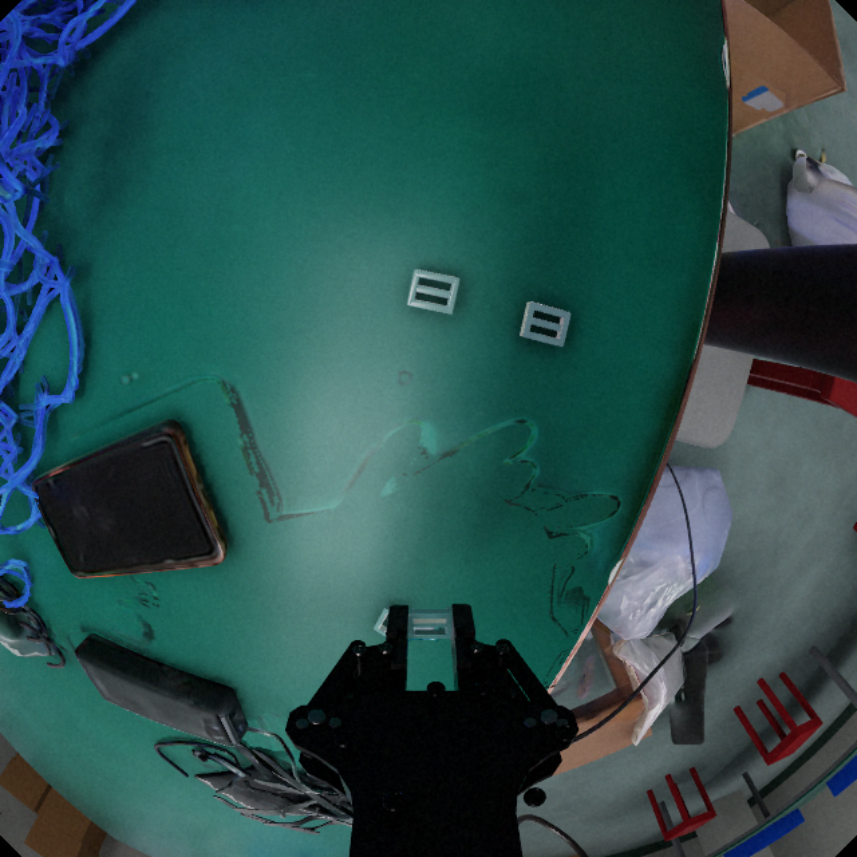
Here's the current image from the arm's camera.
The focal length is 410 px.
To center the black power bank at column 226, row 717 on the tool axis, the gripper moves 155 millimeters left and 150 millimeters down.
The gap from the gripper tips to the black phone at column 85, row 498 is around 217 millimeters.
The forward distance from the fingertips along the gripper's pointing direction to the black power bank at column 226, row 717 is 21 millimeters.
